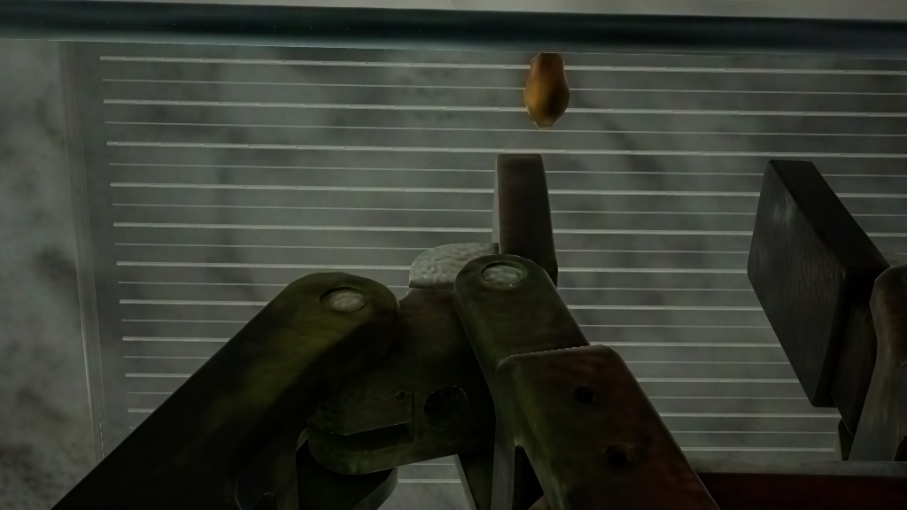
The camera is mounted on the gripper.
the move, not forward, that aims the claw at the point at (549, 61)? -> Left 1 cm, up 0 cm
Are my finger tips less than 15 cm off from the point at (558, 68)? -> Yes
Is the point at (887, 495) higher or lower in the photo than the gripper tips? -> Lower
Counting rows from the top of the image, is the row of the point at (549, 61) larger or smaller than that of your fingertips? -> Smaller
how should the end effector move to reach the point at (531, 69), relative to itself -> Left 1 cm, up 0 cm, forward 7 cm
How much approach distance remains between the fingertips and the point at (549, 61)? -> 7 cm
